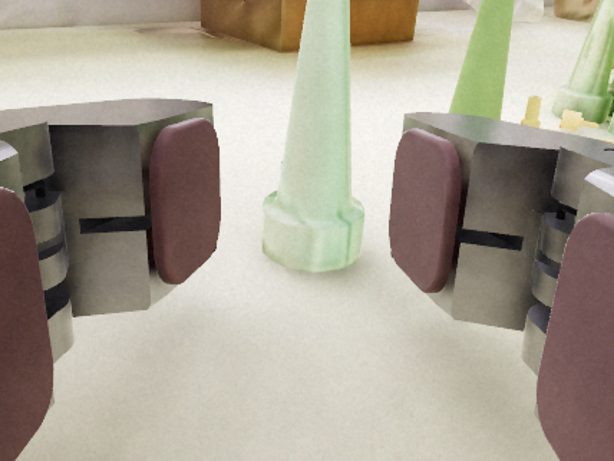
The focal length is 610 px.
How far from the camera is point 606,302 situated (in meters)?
0.062

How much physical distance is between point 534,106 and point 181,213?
0.141m

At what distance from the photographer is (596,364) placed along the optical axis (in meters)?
0.063

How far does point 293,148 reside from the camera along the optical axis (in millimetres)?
164

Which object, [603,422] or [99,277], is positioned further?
[99,277]

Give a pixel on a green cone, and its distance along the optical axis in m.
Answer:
[319,151], 0.161 m

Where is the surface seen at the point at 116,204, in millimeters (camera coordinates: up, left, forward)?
(4, 32, 105)

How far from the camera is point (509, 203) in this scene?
0.103 metres

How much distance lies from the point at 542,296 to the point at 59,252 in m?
0.076

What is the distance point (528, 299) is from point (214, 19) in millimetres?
438

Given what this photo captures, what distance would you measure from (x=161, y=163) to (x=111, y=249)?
17mm

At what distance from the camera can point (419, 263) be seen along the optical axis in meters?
0.121

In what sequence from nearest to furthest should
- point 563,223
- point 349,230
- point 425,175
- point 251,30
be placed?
point 563,223, point 425,175, point 349,230, point 251,30

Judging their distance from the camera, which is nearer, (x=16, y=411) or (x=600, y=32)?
(x=16, y=411)

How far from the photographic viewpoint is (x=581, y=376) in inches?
2.57

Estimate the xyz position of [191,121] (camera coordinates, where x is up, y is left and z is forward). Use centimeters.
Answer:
(2.1, 2.2, 12.1)

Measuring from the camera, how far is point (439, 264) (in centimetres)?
11.1

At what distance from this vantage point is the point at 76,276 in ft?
0.347
